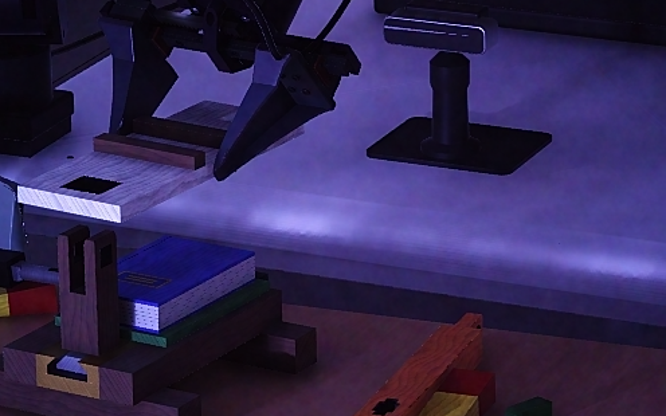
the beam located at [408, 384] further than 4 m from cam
Nope
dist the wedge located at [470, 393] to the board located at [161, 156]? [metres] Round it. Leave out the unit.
0.2
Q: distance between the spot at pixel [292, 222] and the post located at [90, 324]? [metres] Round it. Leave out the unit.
0.4
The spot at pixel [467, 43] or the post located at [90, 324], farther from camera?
spot at pixel [467, 43]
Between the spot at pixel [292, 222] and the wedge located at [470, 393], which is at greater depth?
spot at pixel [292, 222]
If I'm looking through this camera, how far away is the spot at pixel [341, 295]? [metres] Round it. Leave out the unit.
2.9
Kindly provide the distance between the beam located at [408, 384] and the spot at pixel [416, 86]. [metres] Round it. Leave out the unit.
0.7
